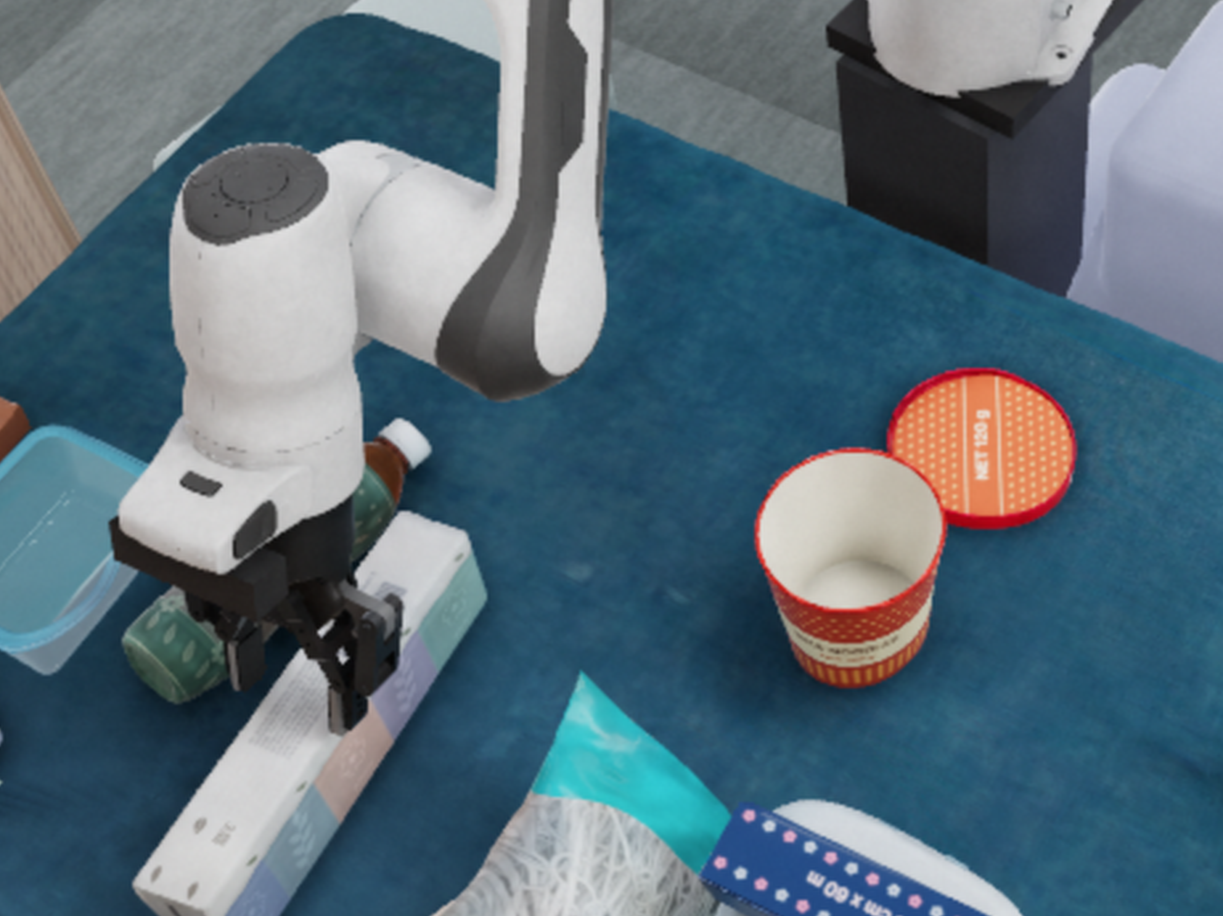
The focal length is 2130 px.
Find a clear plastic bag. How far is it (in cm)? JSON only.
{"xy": [570, 874], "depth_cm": 111.3}
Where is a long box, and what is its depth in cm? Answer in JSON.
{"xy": [244, 893], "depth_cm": 117.8}
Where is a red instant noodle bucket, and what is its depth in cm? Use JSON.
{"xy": [851, 620], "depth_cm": 120.2}
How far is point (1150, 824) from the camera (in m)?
1.226
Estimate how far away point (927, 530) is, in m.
1.262
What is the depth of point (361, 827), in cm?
125.5
